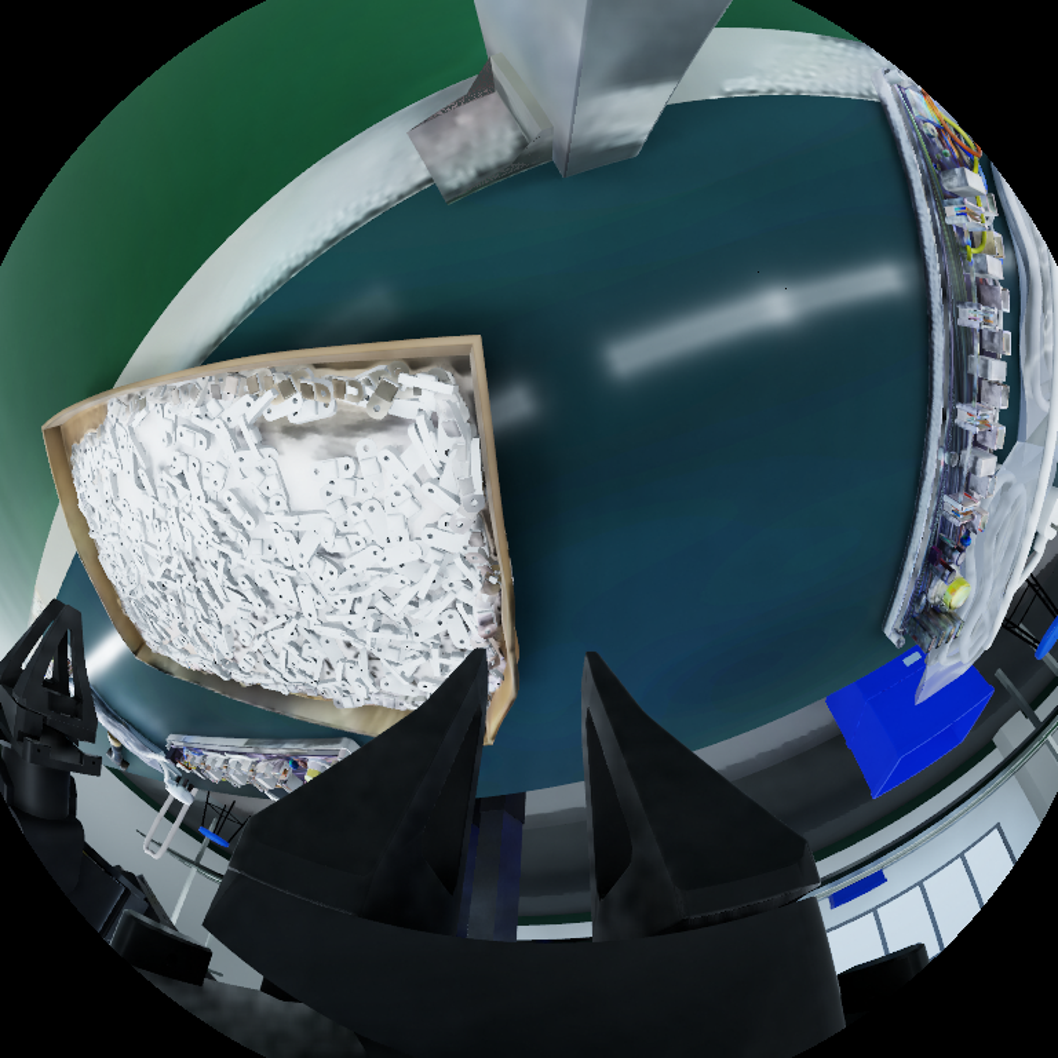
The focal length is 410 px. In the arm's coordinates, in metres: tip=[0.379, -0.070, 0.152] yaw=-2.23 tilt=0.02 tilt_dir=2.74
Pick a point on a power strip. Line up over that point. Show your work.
Power strip: pixel (952, 449)
Spot straight below the gripper: (539, 534)
Offset right in the picture ≈ 0.215 m
Offset up in the picture ≈ 0.062 m
Picture right, in the arm's axes = (cos(yaw), sin(yaw)) = (cos(-2.23), sin(-2.23)) = (-0.612, -0.790)
Picture up, in the arm's axes = (-sin(yaw), cos(yaw)) = (0.790, -0.612)
Move = offset right · picture right + offset up · picture up = 0.215 · (-0.612, -0.790) + 0.062 · (0.790, -0.612) = (-0.083, -0.208) m
Target = tip + move = (0.379, -0.070) + (-0.083, -0.208) = (0.296, -0.278) m
Distance to move = √((-0.083)² + (-0.208)²) = 0.224 m
Lined up to begin with (within 0.02 m)? 0.224 ≥ 0.02, so no
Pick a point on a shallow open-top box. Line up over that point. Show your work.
Shallow open-top box: pixel (320, 714)
Spot straight below the gripper: (539, 534)
Offset right in the picture ≈ -0.123 m
Offset up in the picture ≈ -0.104 m
Picture right, in the arm's axes = (cos(yaw), sin(yaw)) = (cos(-2.23), sin(-2.23)) = (-0.612, -0.790)
Picture up, in the arm's axes = (-sin(yaw), cos(yaw)) = (0.790, -0.612)
Move = offset right · picture right + offset up · picture up = -0.123 · (-0.612, -0.790) + (-0.104) · (0.790, -0.612) = (-0.007, 0.161) m
Target = tip + move = (0.379, -0.070) + (-0.007, 0.161) = (0.372, 0.091) m
Distance to move = √((-0.007)² + 0.161²) = 0.161 m
Lined up to begin with (within 0.02 m)? 0.161 ≥ 0.02, so no
